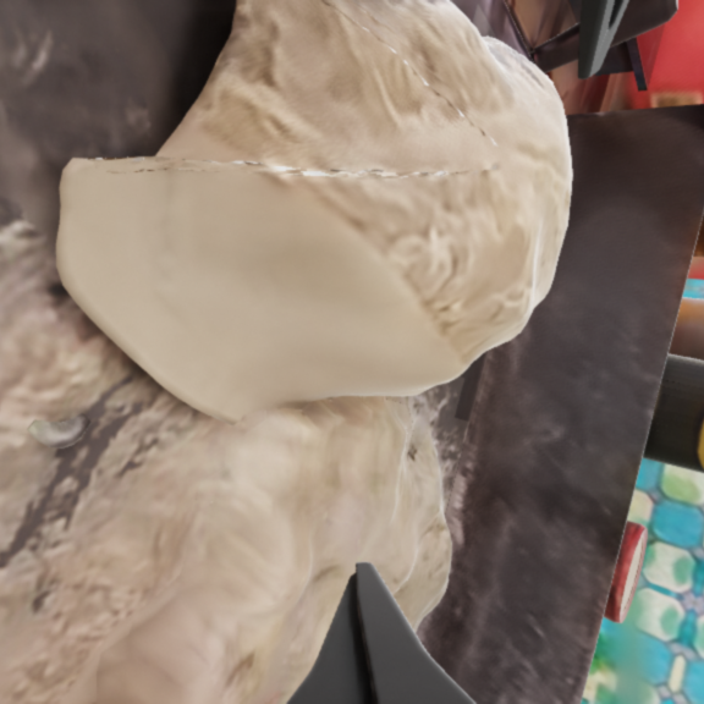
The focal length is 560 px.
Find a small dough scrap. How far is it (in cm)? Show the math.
Location: (64, 429)
Edge pixels: (33, 436), (87, 428)
Apparent size = √((87 − 33)² + (436 − 428)²) = 55 px
Physical size ≈ 1.8 cm
Distance = focal length × physical size ÷ apparent size = 560 × 1.8 ÷ 55 = 18.3 cm
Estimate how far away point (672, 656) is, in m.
0.488
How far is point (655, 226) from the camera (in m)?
0.414
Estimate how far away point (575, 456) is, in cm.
41.5
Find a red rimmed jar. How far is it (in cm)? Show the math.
Location: (630, 573)
Edge pixels: (615, 622), (639, 523)
Apparent size = √((639 − 615)² + (622 − 523)²) = 102 px
Physical size ≈ 7.2 cm
Distance = focal length × physical size ÷ apparent size = 560 × 7.2 ÷ 102 = 39.5 cm
